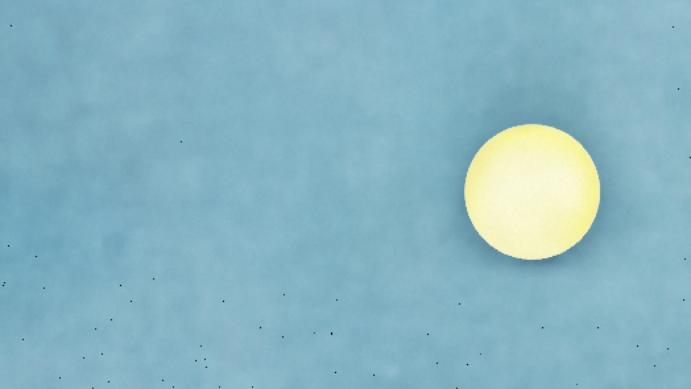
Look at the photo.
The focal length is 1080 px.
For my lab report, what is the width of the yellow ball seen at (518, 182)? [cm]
It's about 5 centimeters across.

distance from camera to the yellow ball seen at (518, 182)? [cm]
Estimated at 39 centimeters.

